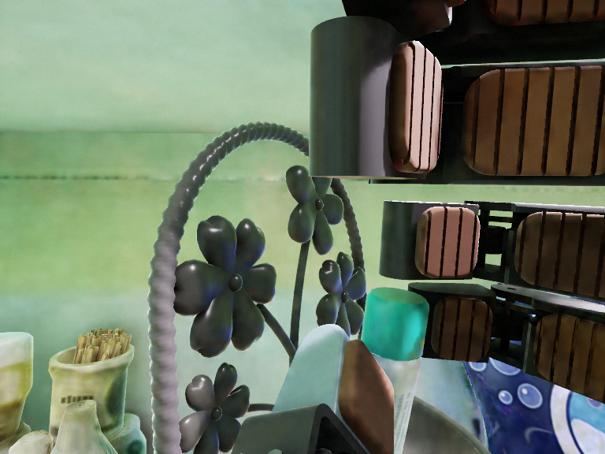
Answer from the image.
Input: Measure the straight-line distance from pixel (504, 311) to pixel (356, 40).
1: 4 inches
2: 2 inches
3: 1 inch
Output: 1
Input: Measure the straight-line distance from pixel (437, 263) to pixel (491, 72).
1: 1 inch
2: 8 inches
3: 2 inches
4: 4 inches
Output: 3
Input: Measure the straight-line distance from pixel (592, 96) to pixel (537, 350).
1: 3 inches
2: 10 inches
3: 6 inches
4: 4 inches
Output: 1
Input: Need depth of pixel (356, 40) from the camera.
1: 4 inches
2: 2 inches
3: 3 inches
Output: 2
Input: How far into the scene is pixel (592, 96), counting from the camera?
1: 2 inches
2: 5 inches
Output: 1
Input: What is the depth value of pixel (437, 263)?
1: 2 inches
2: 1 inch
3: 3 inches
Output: 3
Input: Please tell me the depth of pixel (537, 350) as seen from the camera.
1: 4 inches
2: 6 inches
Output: 1
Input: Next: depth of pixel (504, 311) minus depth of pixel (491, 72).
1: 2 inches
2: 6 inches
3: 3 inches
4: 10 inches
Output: 1
